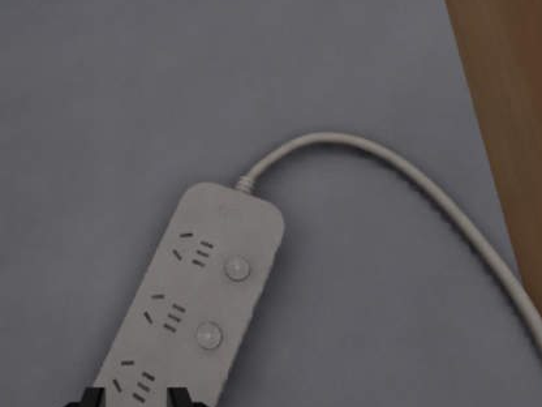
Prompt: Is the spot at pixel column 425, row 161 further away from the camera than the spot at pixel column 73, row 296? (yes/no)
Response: yes

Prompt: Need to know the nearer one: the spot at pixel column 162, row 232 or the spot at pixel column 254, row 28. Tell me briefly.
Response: The spot at pixel column 162, row 232, it seems.

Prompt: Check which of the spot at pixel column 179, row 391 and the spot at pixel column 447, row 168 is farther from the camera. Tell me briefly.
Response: Looks like the spot at pixel column 447, row 168.

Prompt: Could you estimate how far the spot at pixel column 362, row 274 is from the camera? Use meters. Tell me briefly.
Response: 0.277 m or so.

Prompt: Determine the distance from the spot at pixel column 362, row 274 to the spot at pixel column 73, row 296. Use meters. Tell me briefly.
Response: Roughly 0.194 m in a straight line.

